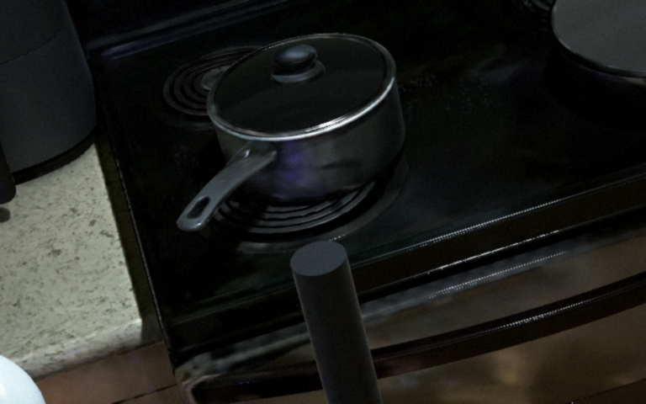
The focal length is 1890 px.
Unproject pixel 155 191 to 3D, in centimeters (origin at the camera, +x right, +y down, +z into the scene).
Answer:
(-17.7, -1.1, 199.8)

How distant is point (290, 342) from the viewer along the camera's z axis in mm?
1850

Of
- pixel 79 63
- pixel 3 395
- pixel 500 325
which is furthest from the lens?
pixel 79 63

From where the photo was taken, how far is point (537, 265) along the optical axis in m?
1.870

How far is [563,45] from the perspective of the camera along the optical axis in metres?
1.918

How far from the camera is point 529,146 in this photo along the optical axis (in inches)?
75.84

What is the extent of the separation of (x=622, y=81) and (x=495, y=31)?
0.926ft

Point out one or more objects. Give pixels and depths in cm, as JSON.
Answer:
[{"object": "pot", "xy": [307, 171], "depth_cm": 187.0}]

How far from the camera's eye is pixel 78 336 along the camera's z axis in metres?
1.905

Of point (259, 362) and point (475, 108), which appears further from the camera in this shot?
point (475, 108)

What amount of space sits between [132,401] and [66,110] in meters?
0.358

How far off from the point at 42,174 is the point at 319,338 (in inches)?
41.23

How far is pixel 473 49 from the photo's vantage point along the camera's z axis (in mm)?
2101

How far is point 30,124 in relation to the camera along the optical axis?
211.9 cm

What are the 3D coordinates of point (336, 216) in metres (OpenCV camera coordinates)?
(0.013, 0.015, 1.872)

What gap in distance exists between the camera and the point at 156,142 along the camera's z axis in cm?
207.7

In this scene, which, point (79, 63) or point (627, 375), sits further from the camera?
point (79, 63)

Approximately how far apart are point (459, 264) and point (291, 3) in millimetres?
550
